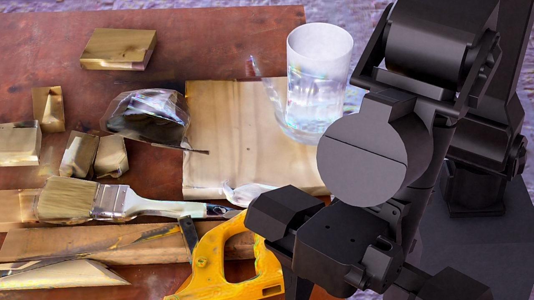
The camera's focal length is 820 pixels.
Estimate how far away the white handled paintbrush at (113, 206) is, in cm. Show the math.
Actual size ~ 18.5 cm
Endpoints: (39, 197), (204, 218)
Size in the image = sqrt((204 - 39)**2 + (218 - 197)**2) = 166 px
Distance = focal length * actual size / size in the image = 820 * 18.5 / 166 = 91.4 cm
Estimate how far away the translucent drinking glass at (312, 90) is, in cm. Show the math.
Actual size ~ 14.1 cm
Endpoints: (305, 137), (323, 22)
Size in the image = sqrt((323 - 305)**2 + (137 - 22)**2) = 116 px
Distance = focal length * actual size / size in the image = 820 * 14.1 / 116 = 99.7 cm
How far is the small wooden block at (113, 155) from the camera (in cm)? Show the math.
Actual size ~ 3.8 cm
Endpoints: (95, 158), (126, 154)
Size in the image = sqrt((126 - 95)**2 + (158 - 154)**2) = 31 px
Distance = focal length * actual size / size in the image = 820 * 3.8 / 31 = 100.5 cm
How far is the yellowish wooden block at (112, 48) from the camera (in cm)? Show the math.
Actual size ~ 9.7 cm
Endpoints: (84, 48), (153, 49)
Size in the image = sqrt((153 - 84)**2 + (49 - 48)**2) = 69 px
Distance = focal length * actual size / size in the image = 820 * 9.7 / 69 = 115.3 cm
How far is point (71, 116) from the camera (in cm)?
108.1
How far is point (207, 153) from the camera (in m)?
0.946
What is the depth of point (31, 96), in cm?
111.4
